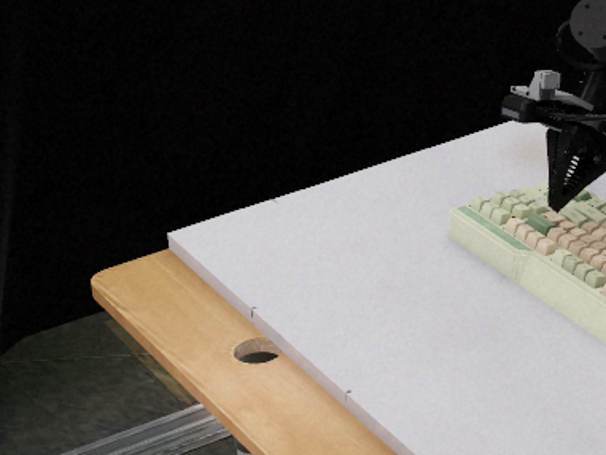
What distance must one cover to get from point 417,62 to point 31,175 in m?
0.657

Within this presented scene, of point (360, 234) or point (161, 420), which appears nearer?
point (360, 234)

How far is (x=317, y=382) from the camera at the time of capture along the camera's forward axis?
257.8 centimetres

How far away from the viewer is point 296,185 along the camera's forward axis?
412.9 cm

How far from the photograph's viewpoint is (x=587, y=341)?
101.06 inches

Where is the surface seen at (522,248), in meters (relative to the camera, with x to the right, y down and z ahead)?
(0.226, 0.022, 2.677)

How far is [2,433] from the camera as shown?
380.5 centimetres

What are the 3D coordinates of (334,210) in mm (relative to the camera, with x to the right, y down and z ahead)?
(35, -18, 2850)

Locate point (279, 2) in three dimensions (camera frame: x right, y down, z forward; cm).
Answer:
(-3.5, -33.1, 383.2)

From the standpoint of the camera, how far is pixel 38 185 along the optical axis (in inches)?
151.06

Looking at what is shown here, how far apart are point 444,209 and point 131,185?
1.186 m

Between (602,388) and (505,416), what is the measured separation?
0.334 feet

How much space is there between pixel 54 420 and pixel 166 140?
0.455 m

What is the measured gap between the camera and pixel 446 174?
2.905m

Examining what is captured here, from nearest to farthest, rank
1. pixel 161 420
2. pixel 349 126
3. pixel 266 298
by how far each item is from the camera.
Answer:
pixel 266 298 < pixel 161 420 < pixel 349 126

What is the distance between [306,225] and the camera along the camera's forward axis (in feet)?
9.273

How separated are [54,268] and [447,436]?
162.1 centimetres

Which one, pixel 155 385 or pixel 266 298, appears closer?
pixel 266 298

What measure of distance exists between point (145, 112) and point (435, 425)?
1495 millimetres

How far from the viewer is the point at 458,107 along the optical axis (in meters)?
4.208

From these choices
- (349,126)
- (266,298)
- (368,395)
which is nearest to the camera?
(368,395)

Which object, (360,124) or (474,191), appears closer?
(474,191)

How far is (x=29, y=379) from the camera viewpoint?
3933 mm
